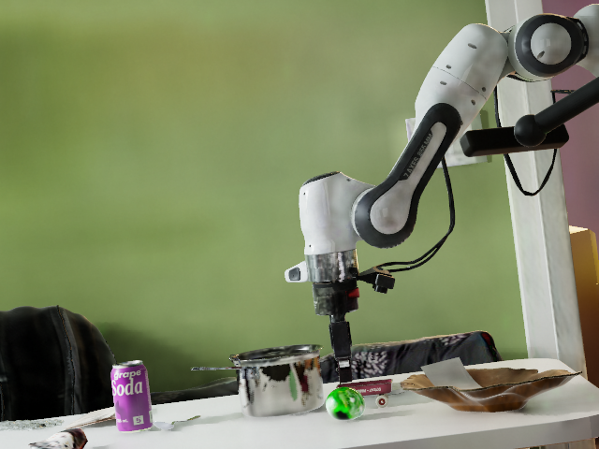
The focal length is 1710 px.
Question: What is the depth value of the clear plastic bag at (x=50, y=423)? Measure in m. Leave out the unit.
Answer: 3.24

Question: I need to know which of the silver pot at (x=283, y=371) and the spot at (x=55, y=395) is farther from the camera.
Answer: spot at (x=55, y=395)

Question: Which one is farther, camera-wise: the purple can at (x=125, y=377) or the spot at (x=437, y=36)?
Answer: spot at (x=437, y=36)

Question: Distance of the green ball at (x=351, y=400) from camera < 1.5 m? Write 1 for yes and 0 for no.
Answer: 0

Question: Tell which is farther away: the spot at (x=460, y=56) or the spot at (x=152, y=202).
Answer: spot at (x=152, y=202)

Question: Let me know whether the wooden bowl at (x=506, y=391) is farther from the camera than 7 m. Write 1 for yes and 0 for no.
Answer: 0

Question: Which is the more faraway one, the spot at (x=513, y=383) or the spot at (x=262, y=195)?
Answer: spot at (x=262, y=195)

